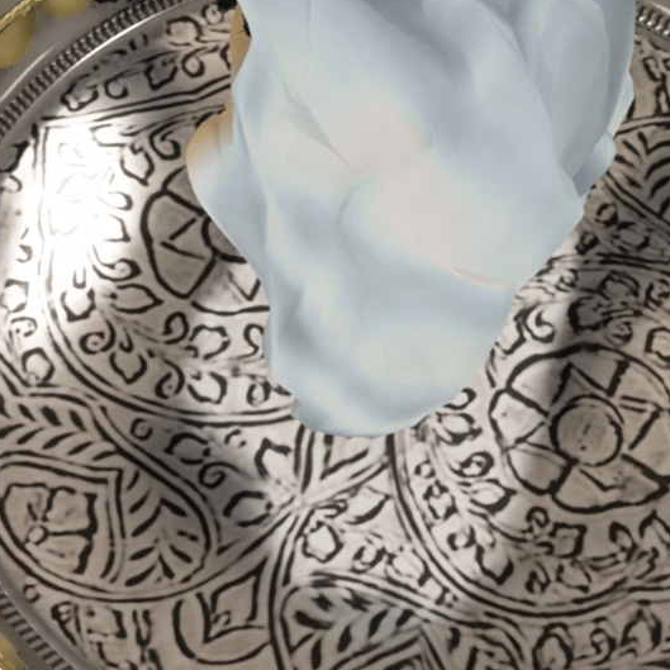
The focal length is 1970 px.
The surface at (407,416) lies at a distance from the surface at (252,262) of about 6 centimetres.
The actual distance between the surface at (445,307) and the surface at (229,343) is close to 12 centimetres.
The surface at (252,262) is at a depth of 51 centimetres.
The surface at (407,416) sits 48 centimetres from the camera.
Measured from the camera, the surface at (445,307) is 45 centimetres away.
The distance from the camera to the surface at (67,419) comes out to 55 centimetres.
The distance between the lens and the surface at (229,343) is 56 centimetres.
